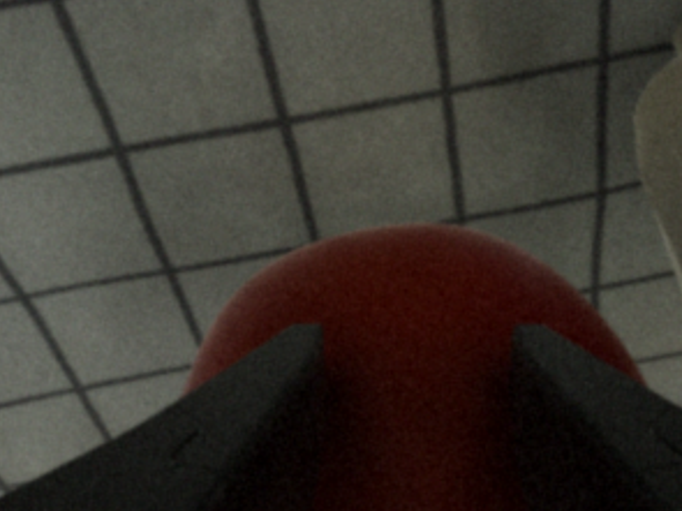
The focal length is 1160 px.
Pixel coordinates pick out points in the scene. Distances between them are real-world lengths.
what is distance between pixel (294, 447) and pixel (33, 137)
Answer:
From pixel (294, 447) to pixel (33, 137) it is 166 mm.
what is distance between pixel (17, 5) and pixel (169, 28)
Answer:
From pixel (17, 5) to pixel (169, 28) it is 32 mm.
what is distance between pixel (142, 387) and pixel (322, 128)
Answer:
From pixel (142, 387) to pixel (322, 128) it is 119 mm.
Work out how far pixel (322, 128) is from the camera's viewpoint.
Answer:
The camera is separated from pixel (322, 128) by 280 mm.
